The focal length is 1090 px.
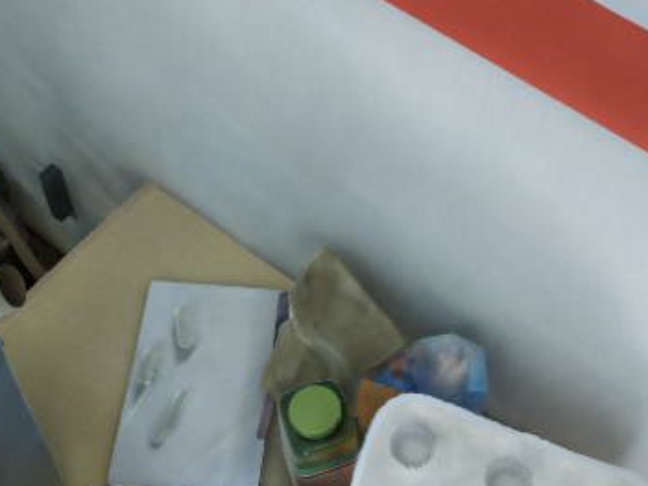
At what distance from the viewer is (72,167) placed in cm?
186.0

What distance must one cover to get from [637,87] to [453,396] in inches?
20.46

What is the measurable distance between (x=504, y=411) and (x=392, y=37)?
606 millimetres

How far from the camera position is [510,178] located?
3.256 ft

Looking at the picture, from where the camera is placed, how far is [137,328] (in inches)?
60.05

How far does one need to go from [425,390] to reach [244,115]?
378 millimetres

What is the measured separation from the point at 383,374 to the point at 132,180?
1.981ft

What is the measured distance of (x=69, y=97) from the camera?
1.63m

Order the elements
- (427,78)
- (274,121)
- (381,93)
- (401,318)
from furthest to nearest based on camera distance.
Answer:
(401,318) > (274,121) > (381,93) > (427,78)

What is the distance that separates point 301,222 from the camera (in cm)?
138.7

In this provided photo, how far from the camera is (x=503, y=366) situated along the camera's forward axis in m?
1.29

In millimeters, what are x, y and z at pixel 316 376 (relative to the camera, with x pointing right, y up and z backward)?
(-9, -167, -1388)

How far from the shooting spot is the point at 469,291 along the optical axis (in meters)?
1.21

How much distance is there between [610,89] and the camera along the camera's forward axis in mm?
808

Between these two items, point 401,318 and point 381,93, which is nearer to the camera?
point 381,93

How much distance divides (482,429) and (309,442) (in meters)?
0.22

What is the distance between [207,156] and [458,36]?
610 mm

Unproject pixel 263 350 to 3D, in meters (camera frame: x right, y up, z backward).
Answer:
(-0.081, -0.144, -1.491)

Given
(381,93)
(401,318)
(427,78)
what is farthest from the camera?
(401,318)

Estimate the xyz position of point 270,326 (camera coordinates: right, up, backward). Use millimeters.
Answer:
(-72, -113, -1509)

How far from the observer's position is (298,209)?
1366mm
